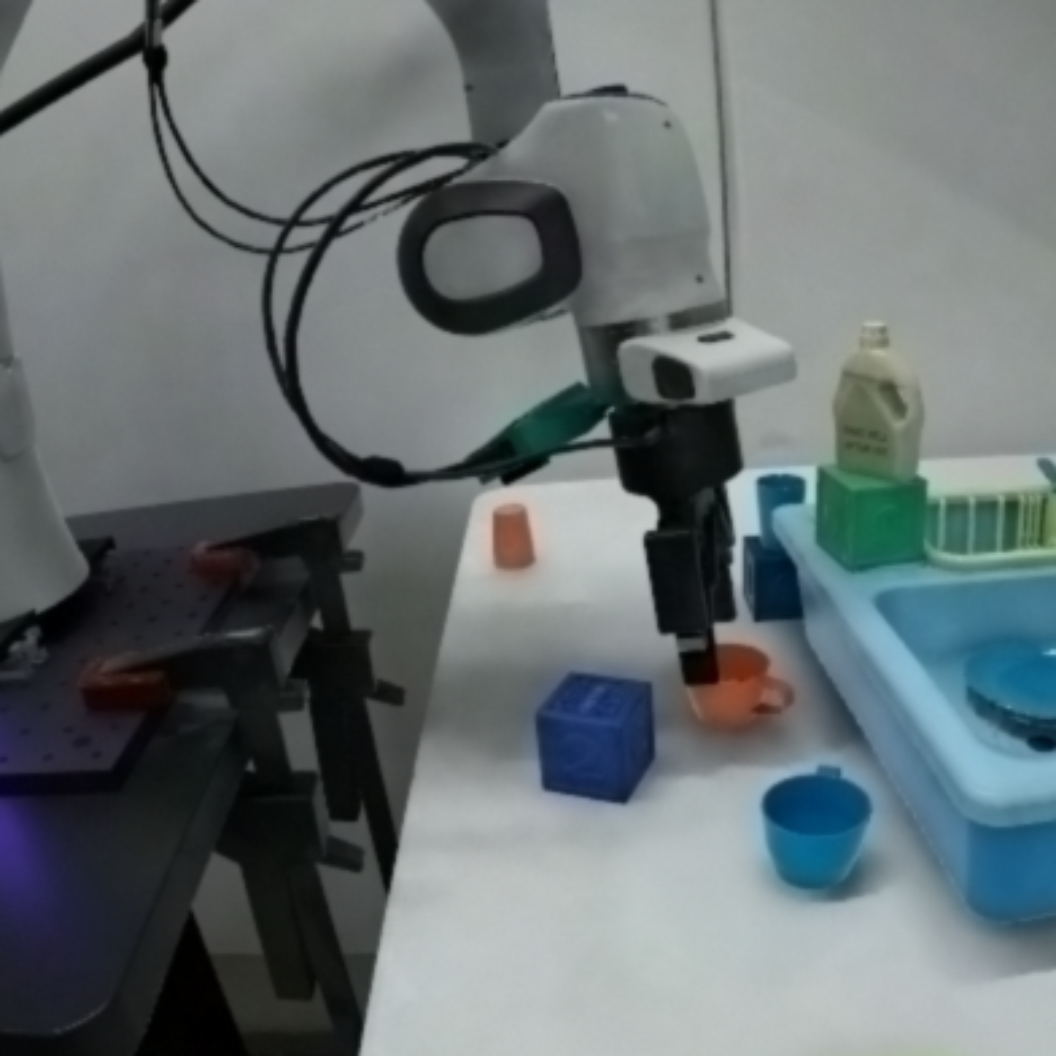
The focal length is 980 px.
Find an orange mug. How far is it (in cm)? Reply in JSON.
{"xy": [747, 696], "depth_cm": 60.7}
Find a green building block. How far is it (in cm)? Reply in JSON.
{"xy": [876, 510], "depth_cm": 57.5}
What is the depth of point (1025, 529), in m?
0.720
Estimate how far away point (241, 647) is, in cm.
42.2
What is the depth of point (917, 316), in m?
1.106
